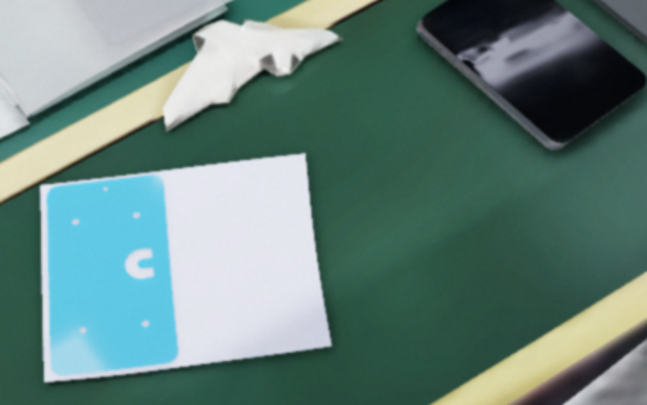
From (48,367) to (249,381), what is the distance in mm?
174

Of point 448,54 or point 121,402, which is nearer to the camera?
point 121,402

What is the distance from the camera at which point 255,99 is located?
1563 millimetres

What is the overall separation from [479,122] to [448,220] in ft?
0.376

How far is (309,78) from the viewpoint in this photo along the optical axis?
62.06 inches

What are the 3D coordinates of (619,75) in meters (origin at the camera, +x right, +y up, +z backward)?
(0.278, 0.119, -1.553)

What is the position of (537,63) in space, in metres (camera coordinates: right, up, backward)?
(0.203, 0.132, -1.563)

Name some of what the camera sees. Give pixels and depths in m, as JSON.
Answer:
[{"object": "blue white sheet", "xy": [230, 224], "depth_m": 1.479}, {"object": "black phone", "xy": [568, 68], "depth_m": 1.559}, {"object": "blue film", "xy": [99, 271], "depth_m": 1.452}]

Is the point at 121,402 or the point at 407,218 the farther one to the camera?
the point at 407,218

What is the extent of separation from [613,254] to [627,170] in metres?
0.093

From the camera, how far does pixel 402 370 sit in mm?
1398

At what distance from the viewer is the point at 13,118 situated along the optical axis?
1545 millimetres

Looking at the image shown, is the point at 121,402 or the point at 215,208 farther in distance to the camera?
the point at 215,208

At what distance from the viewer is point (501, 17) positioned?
1.595 meters

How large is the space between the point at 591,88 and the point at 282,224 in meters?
0.321

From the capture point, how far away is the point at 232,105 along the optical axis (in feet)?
5.117

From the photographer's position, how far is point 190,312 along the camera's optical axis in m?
1.429

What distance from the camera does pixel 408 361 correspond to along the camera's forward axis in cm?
140.2
